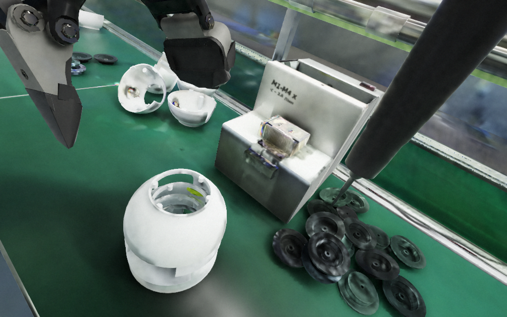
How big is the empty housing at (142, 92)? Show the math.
Actual span ≈ 7.8 cm
Endpoints: (142, 64), (142, 113)
Span in the image = 113 - 64 = 49 px
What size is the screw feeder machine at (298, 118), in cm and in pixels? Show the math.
Actual span ≈ 20.2 cm
Endpoints: (246, 192), (334, 69)
Span in the image = √((334 - 246)² + (192 - 69)²) = 151 px
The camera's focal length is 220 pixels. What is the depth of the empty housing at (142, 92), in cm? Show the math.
Distance = focal length · actual span / span in the image = 220 · 7.8 / 49 = 35.0 cm
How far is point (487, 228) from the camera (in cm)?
37.0
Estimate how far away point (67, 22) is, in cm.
9.2
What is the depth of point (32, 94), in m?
0.104
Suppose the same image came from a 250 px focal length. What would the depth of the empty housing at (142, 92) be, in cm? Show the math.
Distance = focal length · actual span / span in the image = 250 · 7.8 / 49 = 39.8 cm
